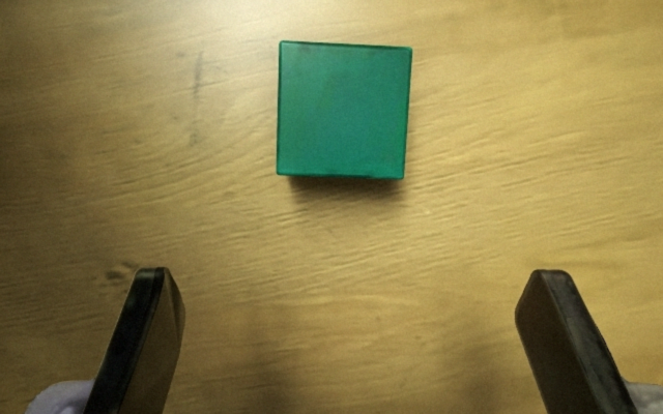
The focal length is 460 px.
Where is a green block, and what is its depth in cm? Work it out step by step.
Location: (339, 125)
Endpoints: (340, 177), (345, 43)
Apparent size = sqrt((345 - 340)**2 + (177 - 43)**2) = 134 px
Physical size ~ 5.0 cm
Distance from the camera = focal length * physical size / apparent size = 460 * 5.0 / 134 = 17.2 cm
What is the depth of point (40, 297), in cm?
23.3
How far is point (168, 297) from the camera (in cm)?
10.6
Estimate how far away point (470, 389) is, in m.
0.255
